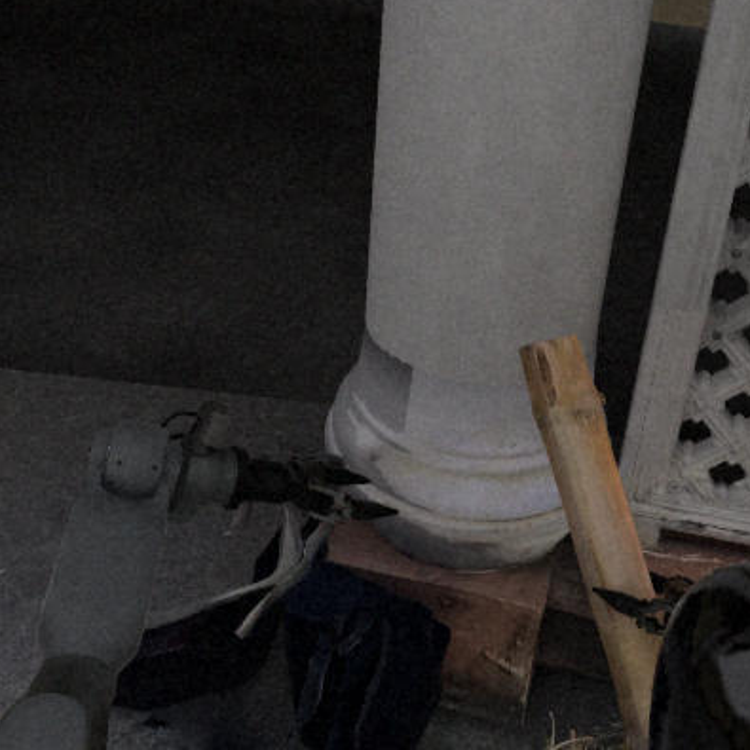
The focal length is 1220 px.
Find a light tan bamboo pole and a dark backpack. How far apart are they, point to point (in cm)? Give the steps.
Light tan bamboo pole: pixel (564, 376), depth ≈ 146.1 cm
Dark backpack: pixel (388, 648), depth ≈ 178.7 cm
Gap across the image ≈ 48.0 cm
Depth gap = 178.7 − 146.1 = 32.6 cm
Total distance = √(gap across the image² + depth gap²) = √(48.0² + 32.6²) = 58.0 cm
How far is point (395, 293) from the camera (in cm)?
178.6
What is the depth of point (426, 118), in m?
1.619
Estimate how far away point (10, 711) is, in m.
1.049
